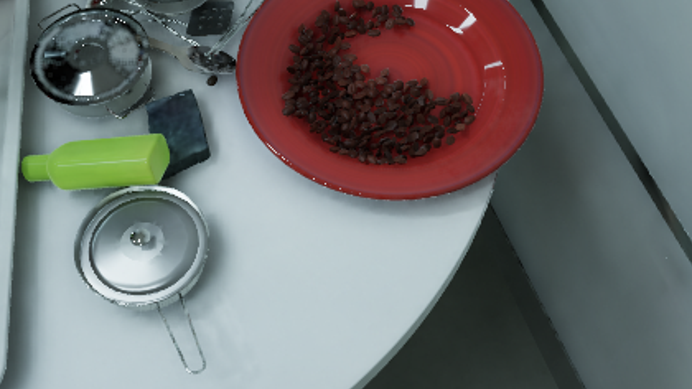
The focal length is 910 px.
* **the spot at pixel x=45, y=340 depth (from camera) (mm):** 668
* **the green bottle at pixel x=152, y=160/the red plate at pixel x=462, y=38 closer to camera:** green bottle
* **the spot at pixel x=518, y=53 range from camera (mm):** 780
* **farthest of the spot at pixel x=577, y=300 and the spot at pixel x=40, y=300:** spot at pixel x=577, y=300
